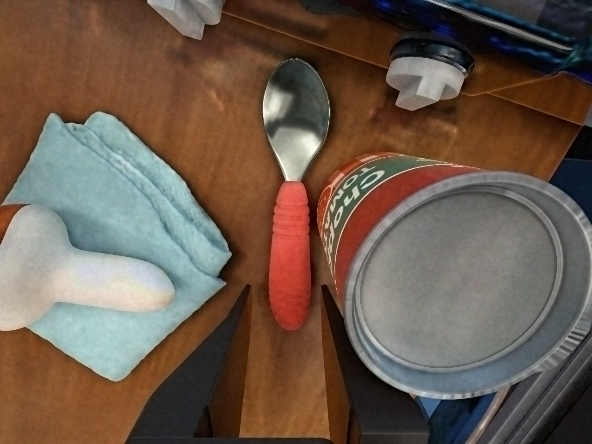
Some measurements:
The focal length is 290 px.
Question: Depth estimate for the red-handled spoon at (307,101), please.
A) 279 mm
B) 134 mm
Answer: B

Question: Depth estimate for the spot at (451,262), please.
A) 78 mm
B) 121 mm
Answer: A

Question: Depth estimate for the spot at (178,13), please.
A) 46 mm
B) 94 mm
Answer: B

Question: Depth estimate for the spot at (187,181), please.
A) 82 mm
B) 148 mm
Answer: B

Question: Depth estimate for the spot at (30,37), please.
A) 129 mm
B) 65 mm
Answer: A

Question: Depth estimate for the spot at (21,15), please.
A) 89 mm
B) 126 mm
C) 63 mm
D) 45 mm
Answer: B

